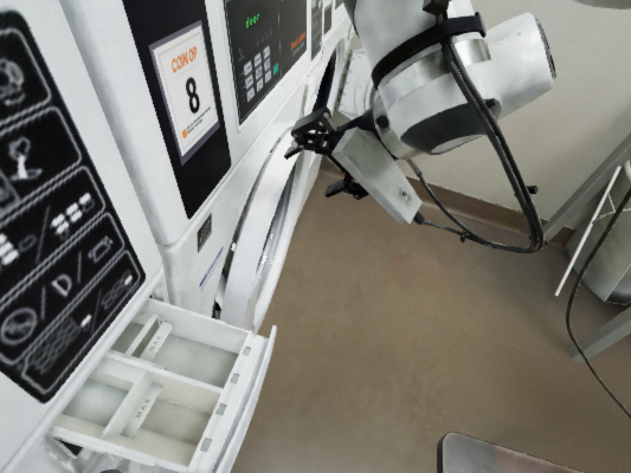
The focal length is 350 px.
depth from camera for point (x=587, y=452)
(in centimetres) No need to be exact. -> Depth: 118 centimetres.
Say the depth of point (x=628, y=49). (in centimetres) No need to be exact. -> Depth: 134 centimetres.
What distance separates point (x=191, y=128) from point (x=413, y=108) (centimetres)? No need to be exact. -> I get 20 centimetres.
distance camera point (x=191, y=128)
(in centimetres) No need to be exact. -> 33 centimetres or so.
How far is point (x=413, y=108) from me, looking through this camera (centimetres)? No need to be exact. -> I'd estimate 28 centimetres.
